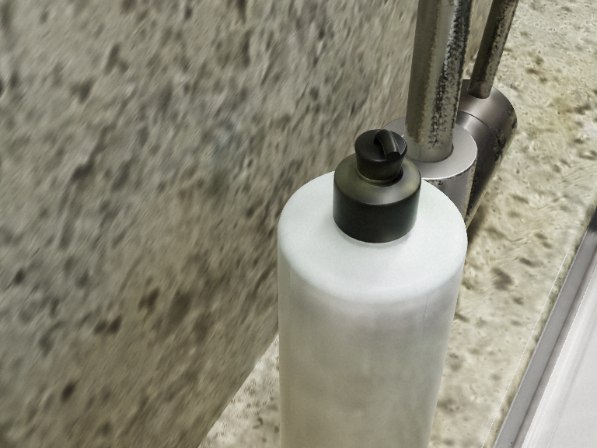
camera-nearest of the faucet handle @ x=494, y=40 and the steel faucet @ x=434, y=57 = The steel faucet
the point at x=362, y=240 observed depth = 27 cm
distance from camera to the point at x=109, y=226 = 29 cm
